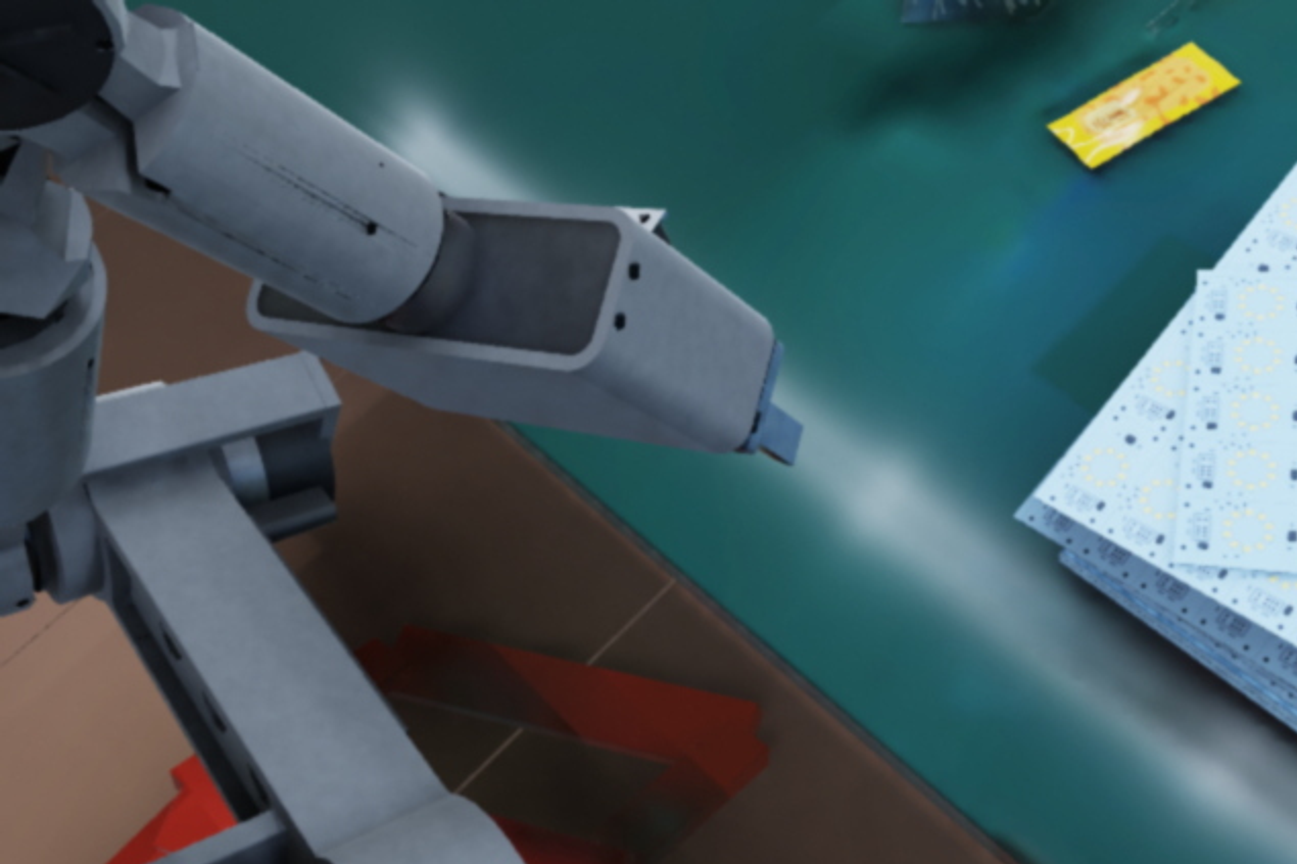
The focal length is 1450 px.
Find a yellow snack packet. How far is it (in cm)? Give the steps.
Pixel: (1128, 125)
Endpoints: (1070, 146), (1217, 61)
Apparent span = sqrt((1217 - 1070)^2 + (146 - 61)^2) = 170 px
Actual span: about 11.2 cm
Depth = focal length * actual span / apparent span = 1450 * 11.2 / 170 = 95.5 cm
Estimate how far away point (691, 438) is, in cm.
43.5
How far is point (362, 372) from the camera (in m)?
0.471
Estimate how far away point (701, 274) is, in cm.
41.7
